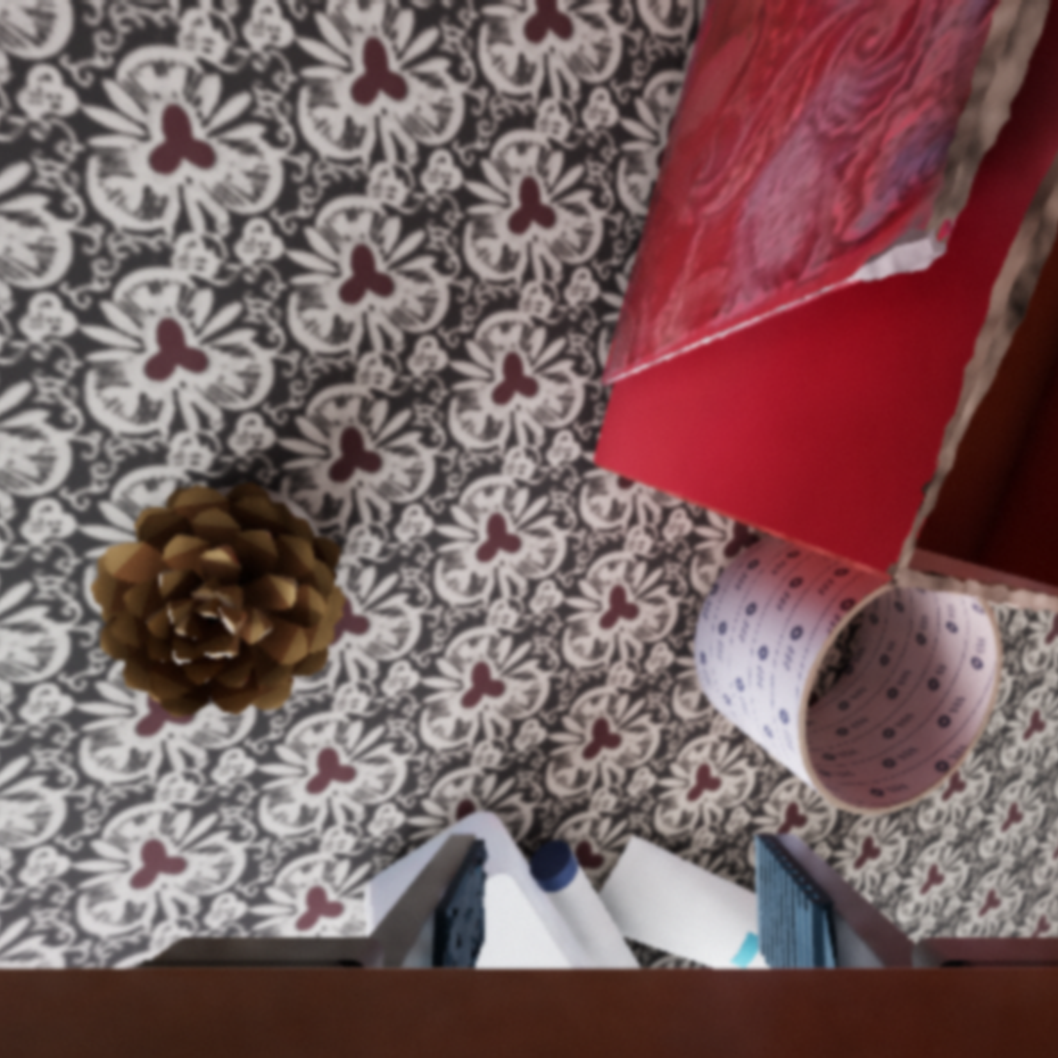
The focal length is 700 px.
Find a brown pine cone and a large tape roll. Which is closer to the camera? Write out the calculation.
Brown pine cone: at (255, 613), depth ~ 13.6 cm
Large tape roll: at (927, 731), depth ~ 23.6 cm
Comparison: 13.6 < 23.6
Closer to the camera: brown pine cone
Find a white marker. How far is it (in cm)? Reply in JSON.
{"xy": [572, 893], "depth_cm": 23.0}
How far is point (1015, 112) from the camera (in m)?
0.111
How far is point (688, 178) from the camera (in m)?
0.187
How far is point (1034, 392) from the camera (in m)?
0.278
